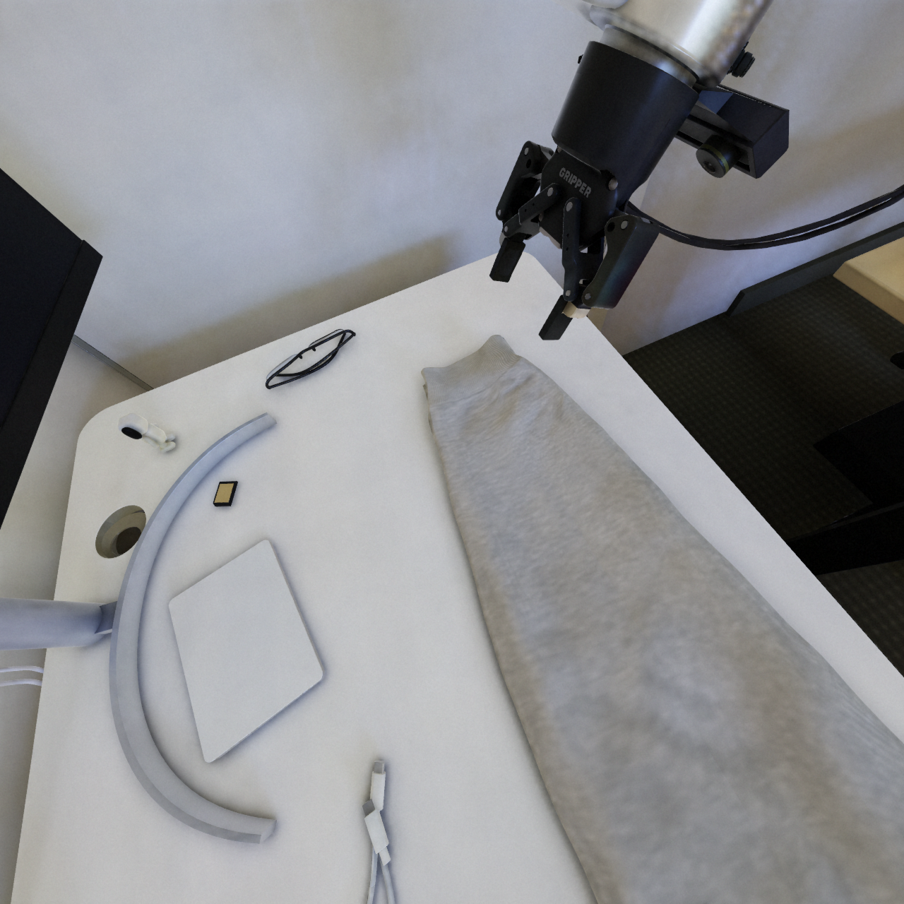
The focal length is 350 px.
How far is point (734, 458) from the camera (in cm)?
113.9
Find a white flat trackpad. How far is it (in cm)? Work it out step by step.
Pixel: (217, 628)
Endpoints: (207, 576), (267, 721)
Span in pixels = √((267 - 207)² + (721 - 576)²) = 157 px
Actual span ≈ 15.8 cm
Distance from the camera = focal length × actual span / span in pixels = 350 × 15.8 / 157 = 35.2 cm
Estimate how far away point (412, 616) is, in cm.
34.4
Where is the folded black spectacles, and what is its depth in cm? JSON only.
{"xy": [293, 358], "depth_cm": 48.7}
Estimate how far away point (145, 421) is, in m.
0.445
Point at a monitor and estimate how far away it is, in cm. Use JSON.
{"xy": [67, 627], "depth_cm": 34.3}
